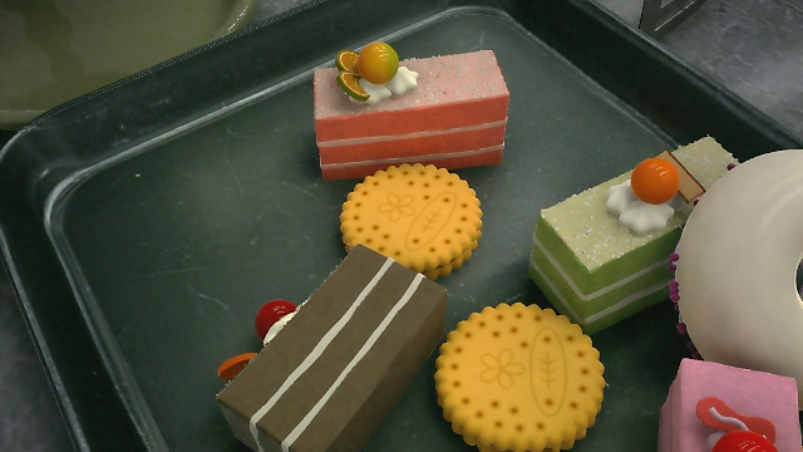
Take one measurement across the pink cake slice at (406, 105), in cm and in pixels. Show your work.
Actual span: about 6.7 cm
Edge pixels: (313, 115), (509, 96)
Apparent span = sqrt((509 - 313)^2 + (115 - 96)^2) = 197 px
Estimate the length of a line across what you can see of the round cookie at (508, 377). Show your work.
Actual span: about 4.7 cm
Edge pixels: (434, 377), (601, 377)
Apparent span = 601 - 434 = 167 px
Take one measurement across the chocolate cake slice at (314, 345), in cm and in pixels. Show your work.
Actual span: about 4.9 cm
Edge pixels: (259, 307), (397, 402)
Apparent span = sqrt((397 - 259)^2 + (402 - 307)^2) = 168 px
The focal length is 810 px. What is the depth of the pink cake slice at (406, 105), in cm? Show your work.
Distance = focal length * actual span / apparent span = 810 * 6.7 / 197 = 27.5 cm
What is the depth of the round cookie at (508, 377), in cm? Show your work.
Distance = focal length * actual span / apparent span = 810 * 4.7 / 167 = 22.8 cm
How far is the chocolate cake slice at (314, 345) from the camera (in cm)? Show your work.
Distance = focal length * actual span / apparent span = 810 * 4.9 / 168 = 23.6 cm
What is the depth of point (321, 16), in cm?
34.0
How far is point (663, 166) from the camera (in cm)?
22.6
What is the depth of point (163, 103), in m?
0.319
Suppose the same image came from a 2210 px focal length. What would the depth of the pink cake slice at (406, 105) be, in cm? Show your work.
Distance = focal length * actual span / apparent span = 2210 * 6.7 / 197 = 75.2 cm
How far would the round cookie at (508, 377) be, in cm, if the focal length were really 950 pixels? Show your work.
Distance = focal length * actual span / apparent span = 950 * 4.7 / 167 = 26.7 cm
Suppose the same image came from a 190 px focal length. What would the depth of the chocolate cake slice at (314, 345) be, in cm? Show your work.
Distance = focal length * actual span / apparent span = 190 * 4.9 / 168 = 5.5 cm
